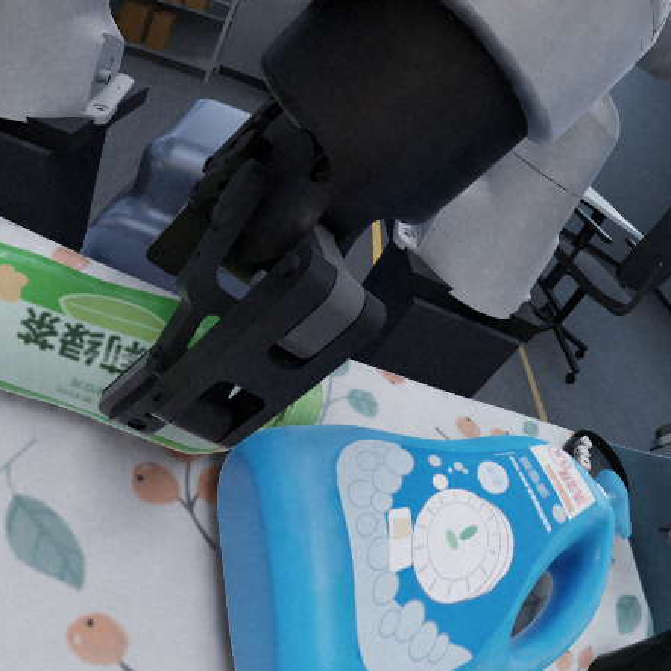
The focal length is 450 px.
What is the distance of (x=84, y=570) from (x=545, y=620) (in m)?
0.210

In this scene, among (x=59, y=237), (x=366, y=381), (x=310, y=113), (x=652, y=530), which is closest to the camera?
(x=310, y=113)

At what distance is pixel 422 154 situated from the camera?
0.102 metres

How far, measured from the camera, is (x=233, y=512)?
16.8 cm

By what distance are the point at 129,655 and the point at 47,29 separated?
42.7cm

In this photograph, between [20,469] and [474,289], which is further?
[474,289]

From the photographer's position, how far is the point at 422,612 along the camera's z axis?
0.456 ft

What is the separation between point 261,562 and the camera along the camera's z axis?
139mm

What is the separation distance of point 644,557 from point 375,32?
1.452 feet

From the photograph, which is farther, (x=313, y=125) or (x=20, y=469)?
(x=20, y=469)

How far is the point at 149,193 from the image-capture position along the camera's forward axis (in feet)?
1.264

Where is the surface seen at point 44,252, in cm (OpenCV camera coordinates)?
(-18.2, -4.6, 24.0)

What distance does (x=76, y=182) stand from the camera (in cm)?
41.0

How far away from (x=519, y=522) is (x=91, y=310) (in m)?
0.206

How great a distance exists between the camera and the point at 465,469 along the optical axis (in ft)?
0.644

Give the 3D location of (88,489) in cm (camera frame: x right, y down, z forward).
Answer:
(-10.3, 7.3, 17.2)

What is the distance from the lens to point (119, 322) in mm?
168
